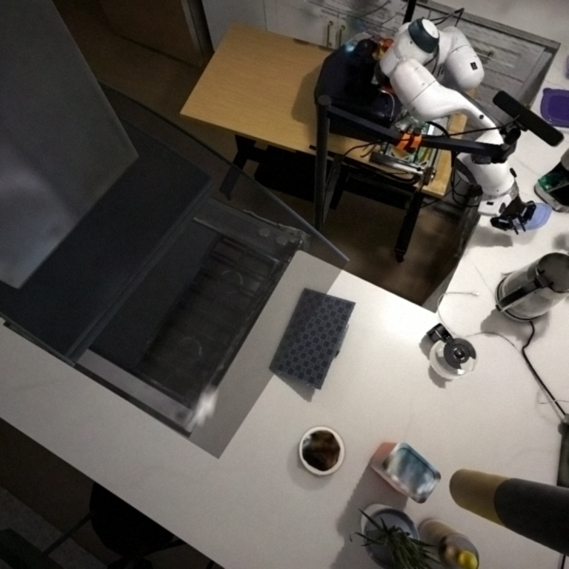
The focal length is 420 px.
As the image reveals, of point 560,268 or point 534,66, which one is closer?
point 560,268

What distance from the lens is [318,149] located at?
1222 millimetres

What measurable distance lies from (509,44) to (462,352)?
1.50 metres

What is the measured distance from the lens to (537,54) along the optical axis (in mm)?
1835

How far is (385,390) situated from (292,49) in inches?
65.00

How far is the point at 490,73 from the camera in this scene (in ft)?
6.63

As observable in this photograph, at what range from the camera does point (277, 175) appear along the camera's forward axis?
236.6 cm

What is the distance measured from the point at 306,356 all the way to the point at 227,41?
63.98 inches

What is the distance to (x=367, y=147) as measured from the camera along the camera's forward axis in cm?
181.8

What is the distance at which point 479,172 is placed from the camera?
117.3 centimetres

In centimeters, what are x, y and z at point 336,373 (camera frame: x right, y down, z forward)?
(16.5, 28.0, 132.0)

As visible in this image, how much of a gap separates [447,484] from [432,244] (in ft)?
5.06

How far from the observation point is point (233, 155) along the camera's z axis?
273.0 cm

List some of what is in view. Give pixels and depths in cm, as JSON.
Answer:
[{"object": "round dish", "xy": [310, 467], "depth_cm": 119.2}, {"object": "coffee pot", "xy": [452, 360], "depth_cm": 122.2}, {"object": "glass kettle", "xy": [522, 295], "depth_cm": 116.8}, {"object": "potted plant", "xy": [384, 544], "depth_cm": 89.5}]

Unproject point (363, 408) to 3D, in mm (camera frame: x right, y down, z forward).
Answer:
(242, 380, 1280)

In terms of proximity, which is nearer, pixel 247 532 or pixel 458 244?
pixel 247 532

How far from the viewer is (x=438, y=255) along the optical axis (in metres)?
2.42

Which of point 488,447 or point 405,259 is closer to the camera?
point 488,447
